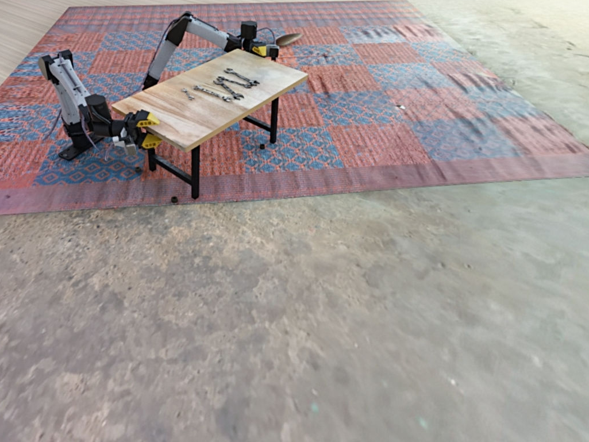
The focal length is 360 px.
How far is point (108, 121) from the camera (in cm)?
110.4
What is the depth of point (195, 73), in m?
1.404
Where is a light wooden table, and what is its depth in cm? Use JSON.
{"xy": [187, 134], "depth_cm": 111.3}
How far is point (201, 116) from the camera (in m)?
1.186
